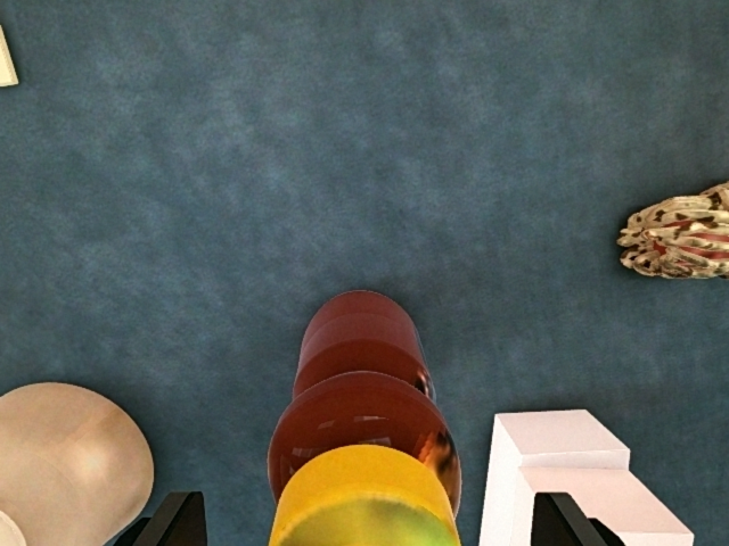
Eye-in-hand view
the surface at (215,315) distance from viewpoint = 0.209 m
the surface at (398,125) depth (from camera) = 0.190 m
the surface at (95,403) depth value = 0.211 m
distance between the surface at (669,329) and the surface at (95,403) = 0.347 m
